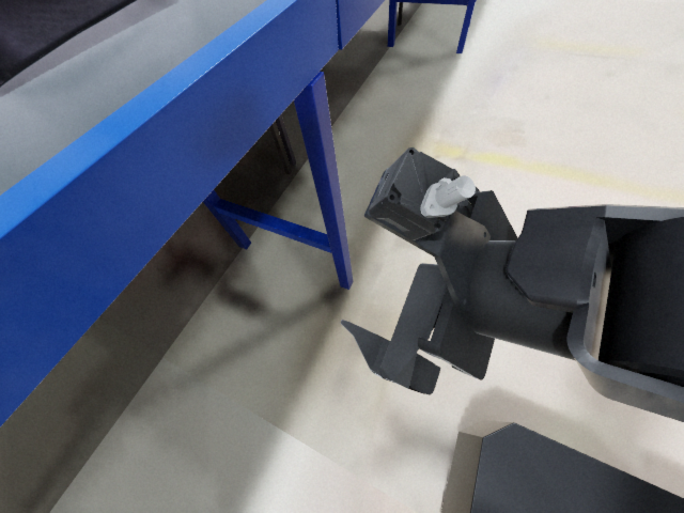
Input: How far does the camera sit from point (652,341) in mm? Reply in plain English.
Output: I'd say 90 mm.
Input: How far does the camera sit from point (509,325) in mm? Reply in plain English.
Output: I'd say 130 mm.
Input: How far does the camera sit from point (525,468) in mm? Reply in plain English.
Output: I'd say 599 mm.
Input: How far does the camera sit from point (627,299) in mm? Reply in plain English.
Output: I'd say 103 mm.
